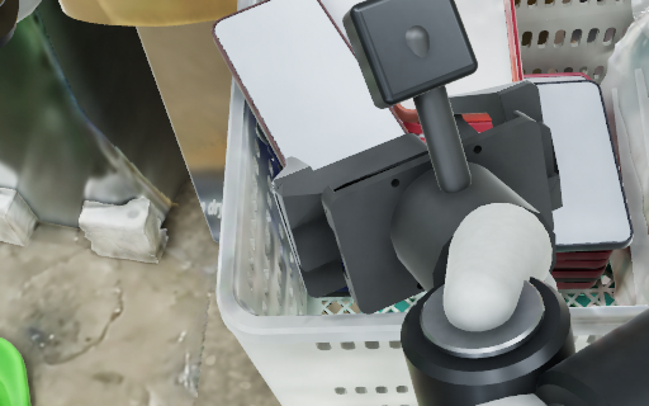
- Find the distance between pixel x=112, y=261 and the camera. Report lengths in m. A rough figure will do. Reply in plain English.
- 1.5 m, roughly.
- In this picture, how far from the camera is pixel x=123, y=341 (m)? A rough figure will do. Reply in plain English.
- Its depth is about 1.4 m.
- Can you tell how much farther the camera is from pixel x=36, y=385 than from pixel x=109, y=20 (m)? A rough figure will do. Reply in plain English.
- Estimated 0.6 m.
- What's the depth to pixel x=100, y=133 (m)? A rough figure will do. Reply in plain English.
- The depth is 1.2 m.
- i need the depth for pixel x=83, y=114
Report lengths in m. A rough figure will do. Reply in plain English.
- 1.2 m or so.
